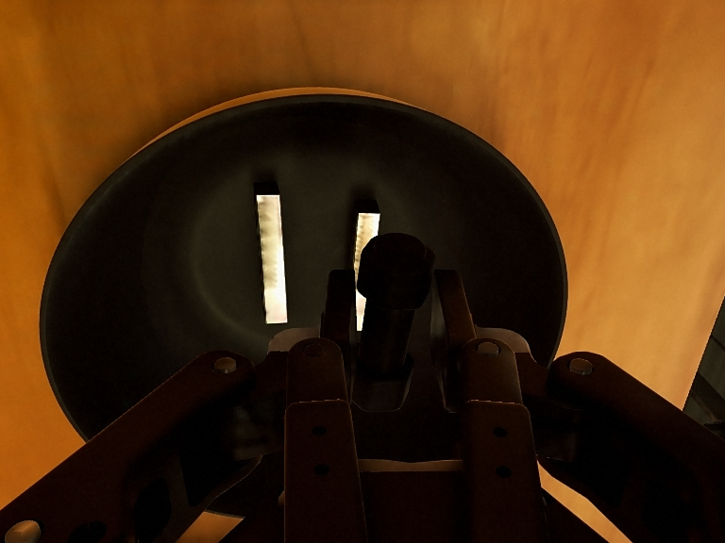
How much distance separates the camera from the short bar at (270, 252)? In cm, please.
~24.2 centimetres
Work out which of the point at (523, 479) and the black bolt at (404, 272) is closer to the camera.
the point at (523, 479)
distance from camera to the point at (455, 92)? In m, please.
~0.240 metres
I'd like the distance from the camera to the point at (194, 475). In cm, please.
~13.5 centimetres
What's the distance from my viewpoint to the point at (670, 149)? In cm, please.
~26.9 centimetres
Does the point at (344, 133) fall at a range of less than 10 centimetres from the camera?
nope
